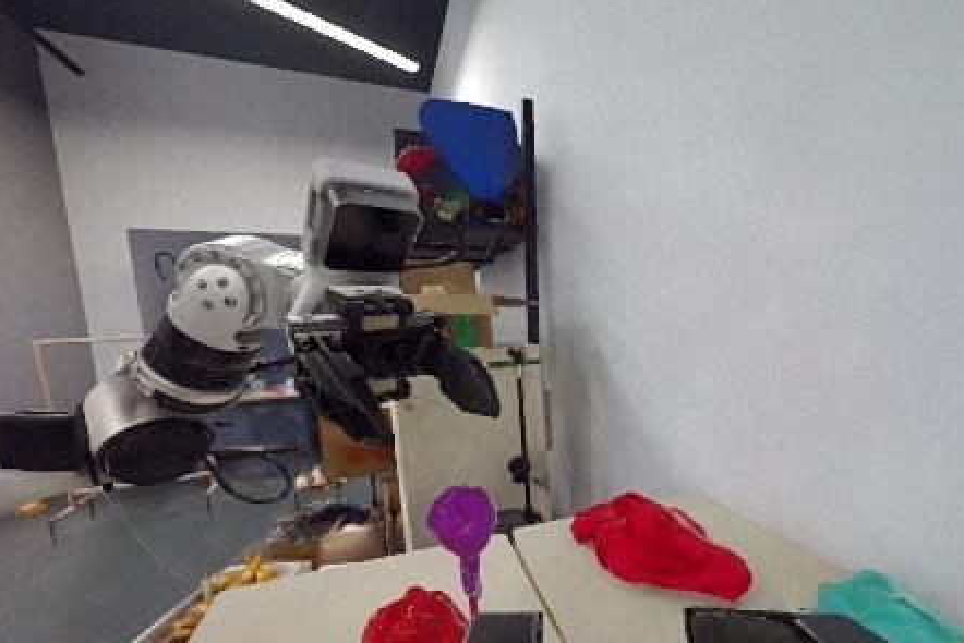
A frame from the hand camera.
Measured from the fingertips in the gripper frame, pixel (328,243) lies 4 inches left, 5 inches up and 4 inches forward.
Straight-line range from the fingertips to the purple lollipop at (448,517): 4 inches.
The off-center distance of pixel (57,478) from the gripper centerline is 13 inches left.
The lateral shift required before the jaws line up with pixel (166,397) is 11 inches left.
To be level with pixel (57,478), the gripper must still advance 8 inches.
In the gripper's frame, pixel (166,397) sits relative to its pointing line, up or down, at 2 inches up.
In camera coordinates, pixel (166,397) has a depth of 11 inches.
